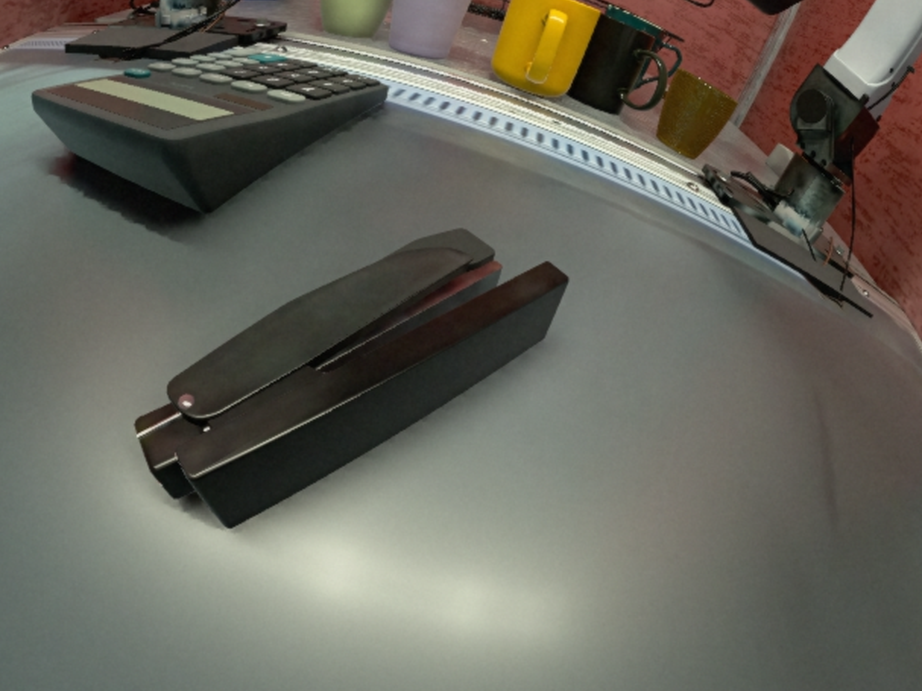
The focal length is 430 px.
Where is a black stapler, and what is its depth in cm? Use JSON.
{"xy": [327, 412], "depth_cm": 7.0}
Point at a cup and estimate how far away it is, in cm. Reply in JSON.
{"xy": [614, 63], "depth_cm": 35.8}
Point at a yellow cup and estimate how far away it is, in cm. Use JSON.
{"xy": [544, 64], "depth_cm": 29.6}
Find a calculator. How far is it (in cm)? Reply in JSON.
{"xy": [231, 114], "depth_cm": 12.6}
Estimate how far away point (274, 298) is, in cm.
11.5
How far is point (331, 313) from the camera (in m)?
0.093
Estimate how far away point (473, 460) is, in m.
0.097
